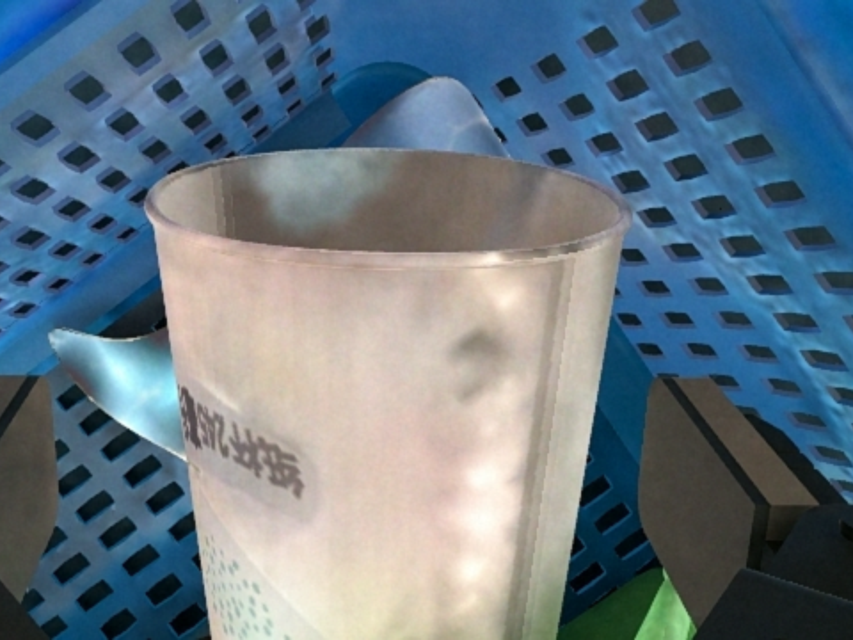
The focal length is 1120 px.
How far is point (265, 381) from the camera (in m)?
0.148
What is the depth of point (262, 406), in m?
0.150
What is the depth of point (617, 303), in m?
0.212
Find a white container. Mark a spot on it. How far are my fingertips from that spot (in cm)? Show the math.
Where the fingertips would meet: pixel (351, 431), depth: about 15.2 cm
White container: pixel (327, 450), depth: about 14.9 cm
Forward = object depth - fingertip depth = 14.9 - 15.2 = -0.3 cm
Right of the fingertips: about -0.3 cm
Down from the fingertips: about 0.2 cm
Total distance = sqrt(forward^2 + right^2 + down^2) = sqrt((-0.3)^2 + (-0.3)^2 + 0.2^2) = 0.5 cm
